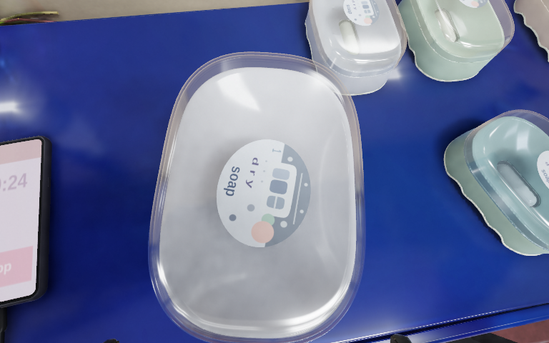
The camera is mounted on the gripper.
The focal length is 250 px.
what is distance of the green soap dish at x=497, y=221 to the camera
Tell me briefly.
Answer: Depth: 24.4 centimetres.
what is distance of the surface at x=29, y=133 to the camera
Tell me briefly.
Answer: Depth: 26.7 centimetres.
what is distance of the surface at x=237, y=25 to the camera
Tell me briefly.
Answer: Depth: 32.0 centimetres.
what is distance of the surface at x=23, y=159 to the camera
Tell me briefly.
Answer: Depth: 24.9 centimetres.
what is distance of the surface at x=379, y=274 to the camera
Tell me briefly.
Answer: Depth: 24.0 centimetres.
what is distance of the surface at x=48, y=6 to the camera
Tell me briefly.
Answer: Depth: 30.4 centimetres.
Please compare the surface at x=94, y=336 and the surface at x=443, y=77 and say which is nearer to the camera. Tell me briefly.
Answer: The surface at x=94, y=336, it seems.
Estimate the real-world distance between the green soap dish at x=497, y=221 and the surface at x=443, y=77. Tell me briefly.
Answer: Looks like 17.0 centimetres.
